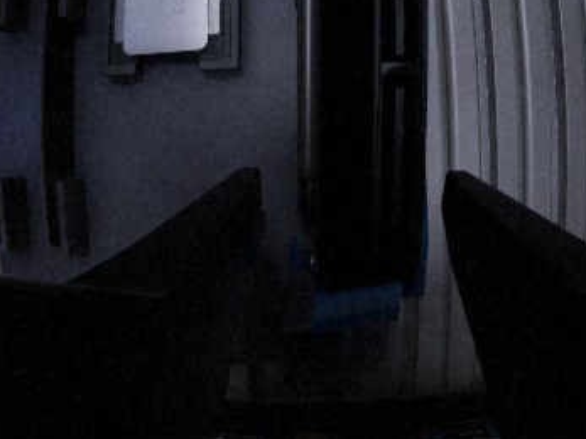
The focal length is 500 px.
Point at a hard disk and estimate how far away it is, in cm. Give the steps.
Position in the image: (353, 129)
Endpoints: (297, 39), (428, 42)
Span in the image = √((428 − 297)² + (42 − 39)²) = 131 px
Real span ≈ 2.3 cm
Distance = focal length × real span / span in the image = 500 × 2.3 / 131 = 8.8 cm
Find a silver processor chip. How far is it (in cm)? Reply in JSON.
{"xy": [186, 19], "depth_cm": 21.5}
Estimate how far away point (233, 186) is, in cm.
9.6
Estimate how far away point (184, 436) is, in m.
0.062
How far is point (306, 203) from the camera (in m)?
0.088
